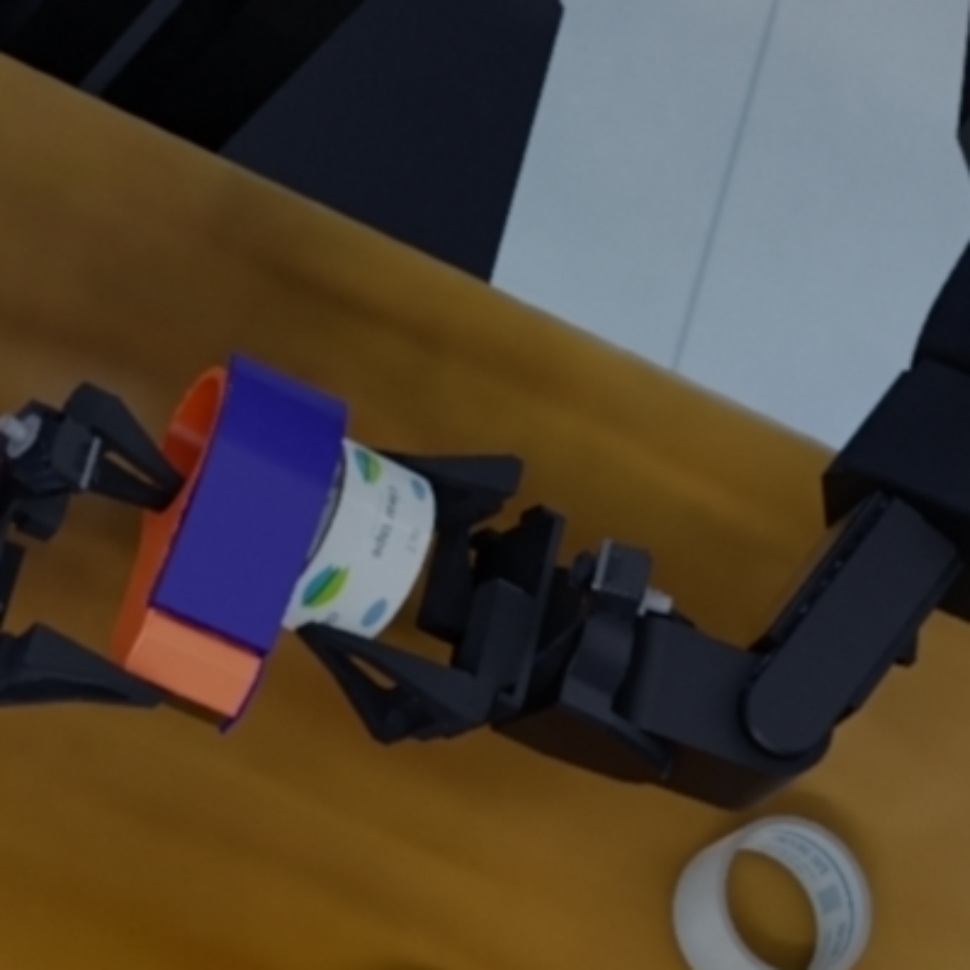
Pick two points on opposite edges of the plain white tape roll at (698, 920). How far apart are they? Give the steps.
Actual size ~ 9.6 cm
Opposite edges: (685, 955), (860, 868)
Apparent size = sqrt((860 - 685)**2 + (955 - 868)**2) = 195 px
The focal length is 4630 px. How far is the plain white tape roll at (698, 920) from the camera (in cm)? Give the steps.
Depth = focal length * actual size / apparent size = 4630 * 9.6 / 195 = 227.9 cm
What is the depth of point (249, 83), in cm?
268.2
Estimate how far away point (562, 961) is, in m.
2.246
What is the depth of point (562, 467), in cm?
232.9
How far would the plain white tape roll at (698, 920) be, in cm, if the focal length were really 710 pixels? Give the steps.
Depth = focal length * actual size / apparent size = 710 * 9.6 / 195 = 35.0 cm
